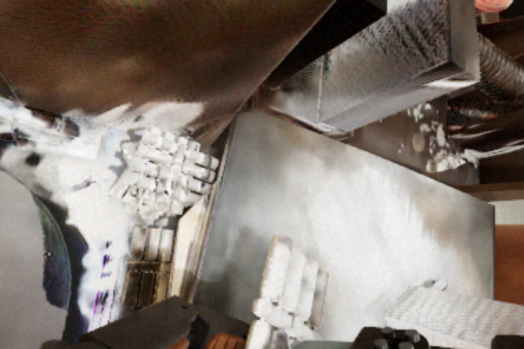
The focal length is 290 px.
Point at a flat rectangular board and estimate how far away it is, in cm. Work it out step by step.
Pixel: (187, 244)
Edges: (175, 235), (201, 241)
Size in pixels = sqrt((201 - 175)**2 + (241 - 235)**2) = 27 px
True size ~ 1.7 cm
Depth = focal length * true size / size in pixels = 290 * 1.7 / 27 = 18.3 cm
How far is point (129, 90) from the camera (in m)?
0.186
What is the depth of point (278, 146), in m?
0.208
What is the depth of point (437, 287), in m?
0.243
